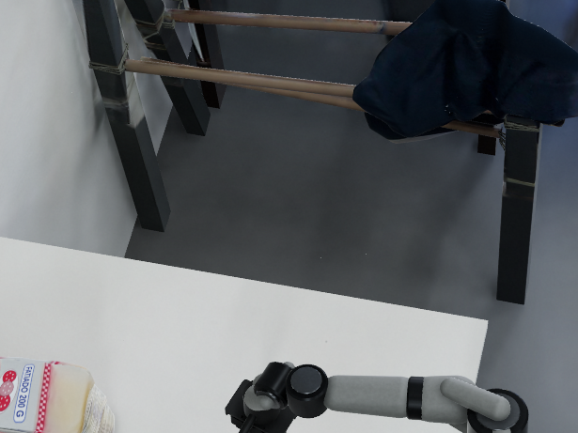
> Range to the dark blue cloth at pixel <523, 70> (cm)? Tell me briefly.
Around 346 centimetres.
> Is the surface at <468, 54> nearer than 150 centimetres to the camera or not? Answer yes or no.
No.
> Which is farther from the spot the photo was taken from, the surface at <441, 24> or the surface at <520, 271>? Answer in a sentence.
My answer is the surface at <520, 271>.
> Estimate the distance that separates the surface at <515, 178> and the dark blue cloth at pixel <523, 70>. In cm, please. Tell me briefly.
About 31 centimetres apart.
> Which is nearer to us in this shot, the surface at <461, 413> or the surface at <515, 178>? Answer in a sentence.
The surface at <461, 413> is closer.
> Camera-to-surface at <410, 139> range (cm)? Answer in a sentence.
I'd say 390 centimetres.
